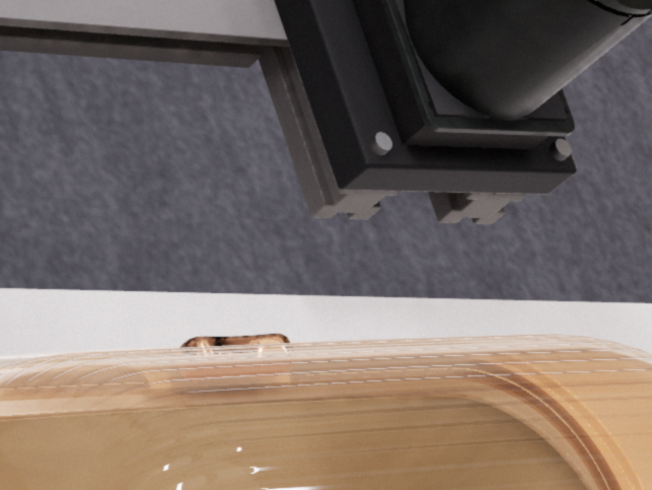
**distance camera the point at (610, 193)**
About 294 centimeters from the camera.

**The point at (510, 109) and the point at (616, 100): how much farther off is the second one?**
My estimate is 146 centimeters.

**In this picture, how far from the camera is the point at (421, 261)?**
278 centimeters from the camera.

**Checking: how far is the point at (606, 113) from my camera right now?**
Close to 299 centimeters.

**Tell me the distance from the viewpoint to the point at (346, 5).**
156 centimeters, roughly.

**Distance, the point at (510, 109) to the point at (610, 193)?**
Estimated: 141 centimeters.

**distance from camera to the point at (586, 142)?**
Somewhere near 296 centimeters.

